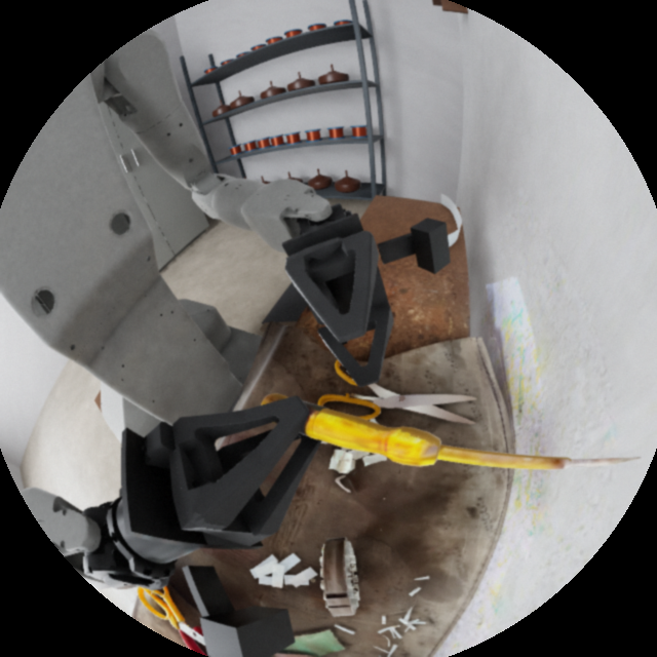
Q: distance camera the yellow handled scissors at (415, 403)
1) 30 cm
2) 63 cm
A: 1
Q: Quick one: how much further out is the surface at (421, 506) than the surface at (364, 303)?
1) 16 cm
2) 9 cm
3) 5 cm
A: 2
Q: Let me check the distance from the yellow handled scissors at (415, 403) to the yellow screwdriver at (423, 449).
1) 12 cm
2) 6 cm
3) 24 cm
A: 3
Q: What's the z-distance of the stator core at (333, 564) from the camera?
1) 14 cm
2) 8 cm
3) 24 cm
4) 41 cm
A: 1
Q: distance the surface at (377, 379) and the stator core at (333, 564)
1) 18 cm
2) 28 cm
A: 1
